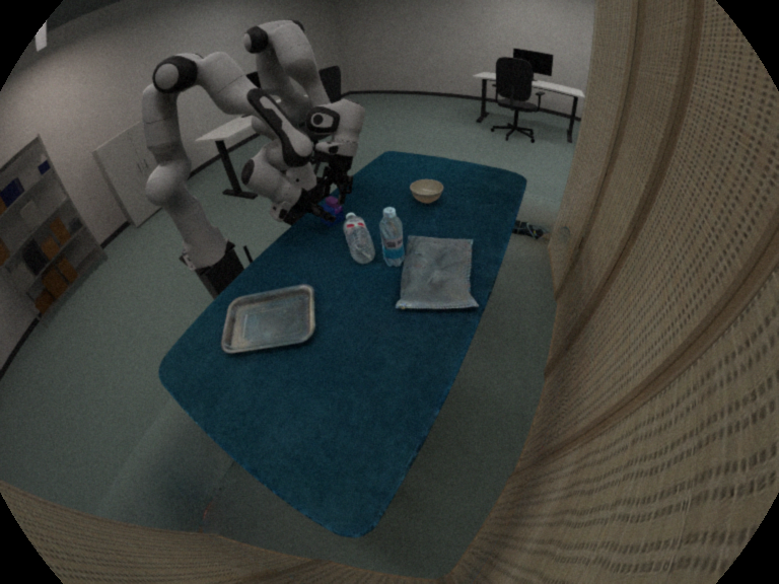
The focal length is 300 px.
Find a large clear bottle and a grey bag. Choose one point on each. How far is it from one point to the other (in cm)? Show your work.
Large clear bottle: pixel (365, 246), depth ≈ 80.1 cm
Grey bag: pixel (425, 267), depth ≈ 77.7 cm
Gap in the image plane ≈ 16.7 cm
Depth gap = 80.1 − 77.7 = 2.4 cm
Distance = √(gap in the image plane² + depth gap²) = √(16.7² + 2.4²) = 16.9 cm
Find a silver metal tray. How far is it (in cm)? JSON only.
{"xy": [251, 316], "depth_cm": 74.8}
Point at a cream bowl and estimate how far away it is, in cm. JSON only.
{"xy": [425, 187], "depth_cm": 106.9}
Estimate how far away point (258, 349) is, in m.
0.66
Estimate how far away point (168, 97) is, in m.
0.54
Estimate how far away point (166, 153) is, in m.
0.66
